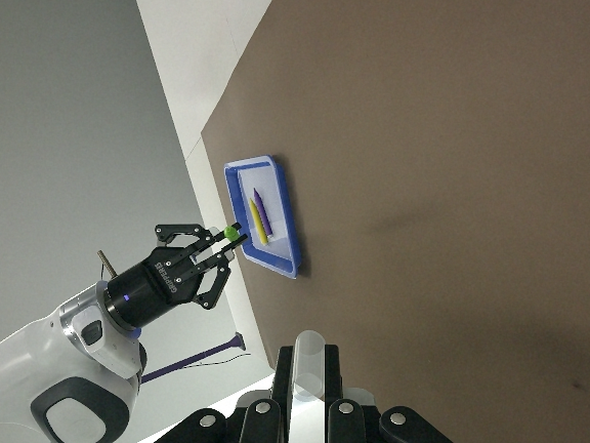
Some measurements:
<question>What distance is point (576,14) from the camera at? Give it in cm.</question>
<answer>26.4</answer>
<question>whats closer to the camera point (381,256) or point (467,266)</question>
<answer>point (467,266)</answer>
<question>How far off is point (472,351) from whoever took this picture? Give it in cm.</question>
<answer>43.8</answer>
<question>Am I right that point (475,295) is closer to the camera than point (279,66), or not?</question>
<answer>Yes</answer>
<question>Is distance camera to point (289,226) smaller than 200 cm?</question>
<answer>Yes</answer>
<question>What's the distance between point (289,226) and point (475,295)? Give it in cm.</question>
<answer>42.5</answer>
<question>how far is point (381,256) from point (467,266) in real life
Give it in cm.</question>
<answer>15.3</answer>
